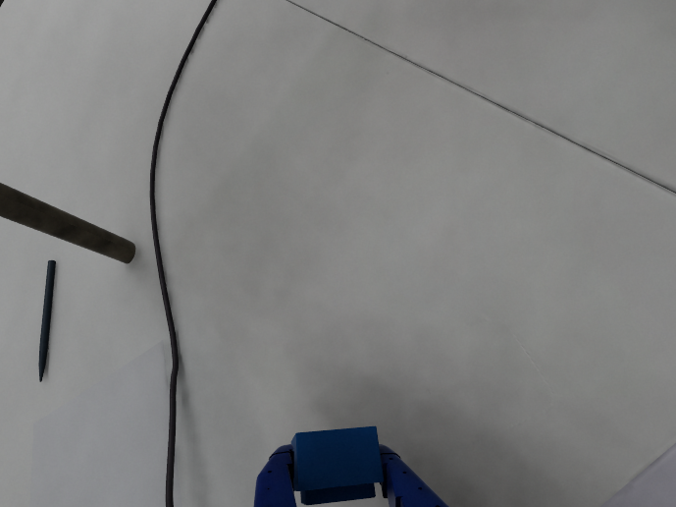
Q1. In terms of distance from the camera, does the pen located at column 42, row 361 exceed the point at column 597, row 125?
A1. Yes

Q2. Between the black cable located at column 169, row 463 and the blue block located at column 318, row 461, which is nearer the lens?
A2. That's the blue block.

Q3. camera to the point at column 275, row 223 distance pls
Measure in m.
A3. That's 0.296 m.

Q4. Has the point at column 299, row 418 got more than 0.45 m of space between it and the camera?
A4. No

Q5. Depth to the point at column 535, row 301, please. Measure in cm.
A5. That's 19.2 cm.

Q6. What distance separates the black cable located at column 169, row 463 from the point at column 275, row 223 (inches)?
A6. 6.8 in

